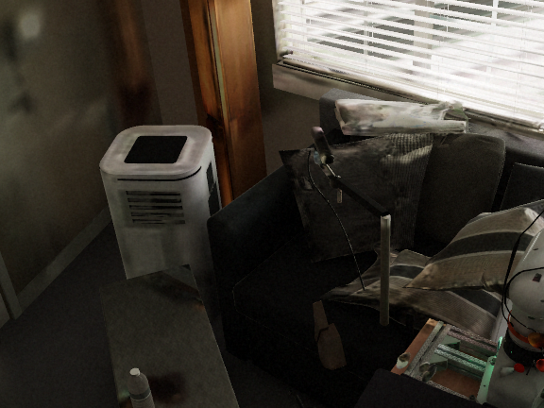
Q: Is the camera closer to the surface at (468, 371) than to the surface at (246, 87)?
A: Yes
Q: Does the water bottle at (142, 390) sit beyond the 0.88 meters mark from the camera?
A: Yes
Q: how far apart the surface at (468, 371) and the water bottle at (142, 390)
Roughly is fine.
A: 0.9 meters
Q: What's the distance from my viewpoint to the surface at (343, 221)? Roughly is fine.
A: 2.6 meters
